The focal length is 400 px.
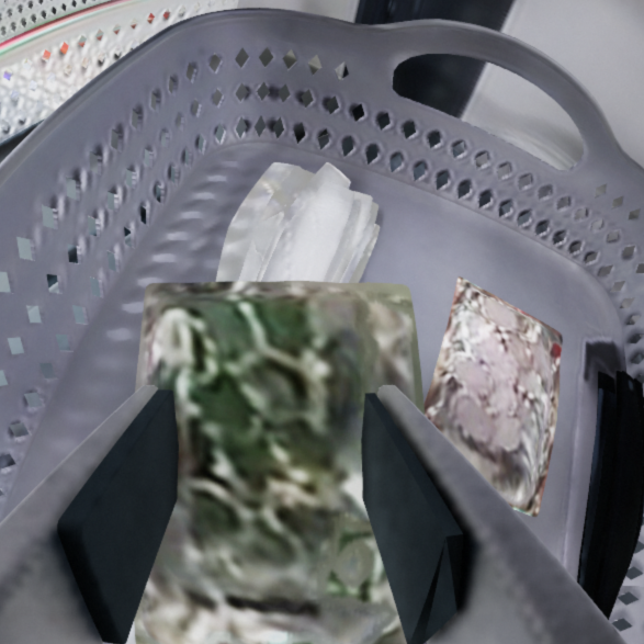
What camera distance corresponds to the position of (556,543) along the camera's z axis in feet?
0.401

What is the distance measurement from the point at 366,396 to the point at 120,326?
0.327 feet

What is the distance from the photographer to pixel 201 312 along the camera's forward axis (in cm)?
8.3

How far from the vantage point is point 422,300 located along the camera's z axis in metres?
0.161

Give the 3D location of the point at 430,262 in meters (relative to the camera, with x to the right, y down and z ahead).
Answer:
(0.048, -0.027, 0.173)

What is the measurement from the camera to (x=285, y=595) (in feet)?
0.217

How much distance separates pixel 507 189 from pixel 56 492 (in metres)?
0.206

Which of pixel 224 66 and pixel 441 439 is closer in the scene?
pixel 441 439

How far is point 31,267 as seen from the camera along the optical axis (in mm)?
89

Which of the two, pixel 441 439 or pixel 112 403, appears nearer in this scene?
pixel 441 439

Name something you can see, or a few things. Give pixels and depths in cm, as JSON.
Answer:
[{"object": "white basket", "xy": [15, 82], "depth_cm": 15.3}]

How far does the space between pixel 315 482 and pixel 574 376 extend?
0.147 m

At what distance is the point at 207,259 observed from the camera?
0.498ft

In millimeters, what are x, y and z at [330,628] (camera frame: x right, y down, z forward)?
(4, 61, 65)

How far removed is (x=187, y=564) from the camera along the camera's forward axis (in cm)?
6.5

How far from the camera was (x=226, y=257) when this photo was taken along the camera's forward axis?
140 millimetres

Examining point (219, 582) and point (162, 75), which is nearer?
point (219, 582)

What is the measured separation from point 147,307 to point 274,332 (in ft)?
0.100
